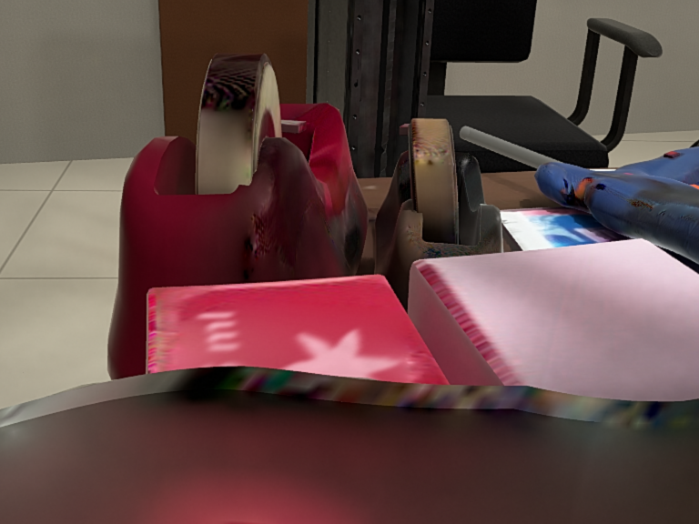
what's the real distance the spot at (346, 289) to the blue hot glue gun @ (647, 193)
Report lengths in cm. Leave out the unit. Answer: 30.9
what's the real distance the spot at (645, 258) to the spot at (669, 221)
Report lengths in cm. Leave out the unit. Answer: 22.3
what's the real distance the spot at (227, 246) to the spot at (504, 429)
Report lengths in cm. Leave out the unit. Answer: 21.0
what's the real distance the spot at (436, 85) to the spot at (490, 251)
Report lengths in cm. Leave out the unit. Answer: 178.4
